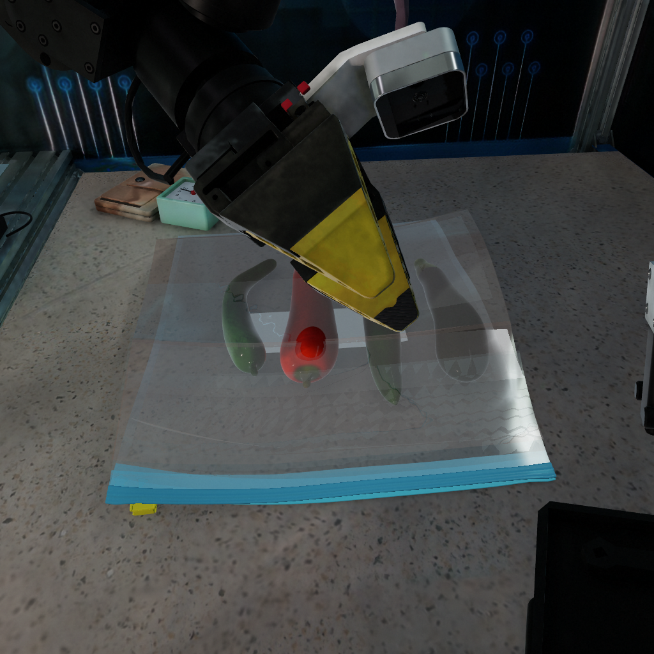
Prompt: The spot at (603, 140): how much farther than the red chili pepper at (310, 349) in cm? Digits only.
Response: 40.7

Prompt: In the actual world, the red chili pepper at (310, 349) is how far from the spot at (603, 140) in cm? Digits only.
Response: 63.2

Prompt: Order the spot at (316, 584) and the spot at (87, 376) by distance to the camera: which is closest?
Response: spot at (316, 584)

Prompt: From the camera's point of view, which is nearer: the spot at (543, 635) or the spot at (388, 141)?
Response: spot at (543, 635)

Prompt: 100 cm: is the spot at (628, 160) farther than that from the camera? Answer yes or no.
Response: no

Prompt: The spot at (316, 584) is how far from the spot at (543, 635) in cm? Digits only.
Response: 23.0

